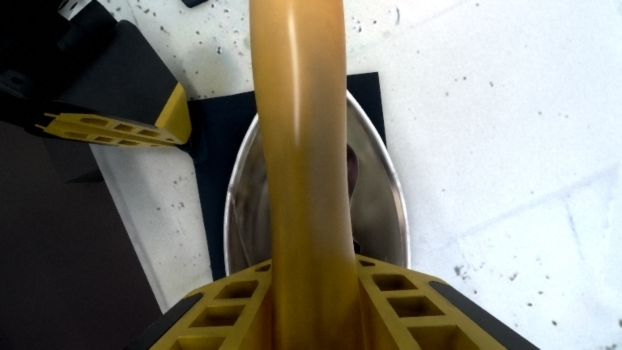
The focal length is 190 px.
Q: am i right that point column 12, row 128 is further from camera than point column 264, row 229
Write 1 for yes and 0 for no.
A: 1
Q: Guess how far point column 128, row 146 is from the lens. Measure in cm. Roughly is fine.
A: 14
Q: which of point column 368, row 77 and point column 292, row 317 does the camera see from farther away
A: point column 368, row 77
